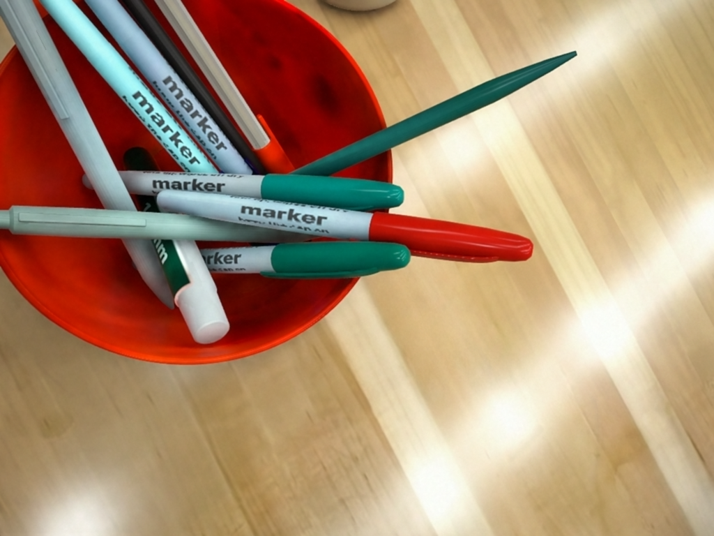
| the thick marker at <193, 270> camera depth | 175 millimetres |
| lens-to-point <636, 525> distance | 262 millimetres |
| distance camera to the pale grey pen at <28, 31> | 147 millimetres |
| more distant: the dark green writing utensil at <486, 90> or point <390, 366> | point <390, 366> |
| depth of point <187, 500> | 222 millimetres |
